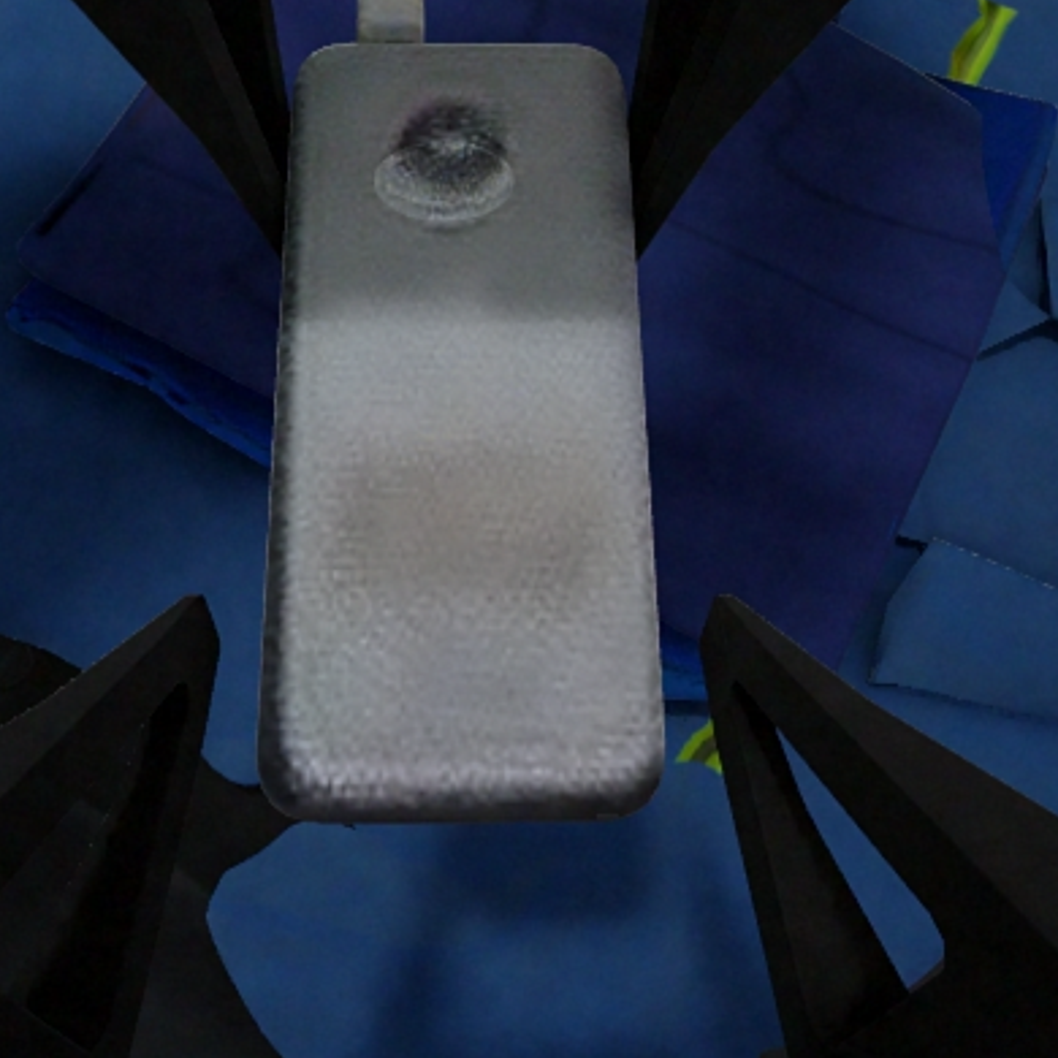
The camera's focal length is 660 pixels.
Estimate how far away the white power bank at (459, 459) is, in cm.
12.9
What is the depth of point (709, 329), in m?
0.271
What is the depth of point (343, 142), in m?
0.134
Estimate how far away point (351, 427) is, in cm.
12.2
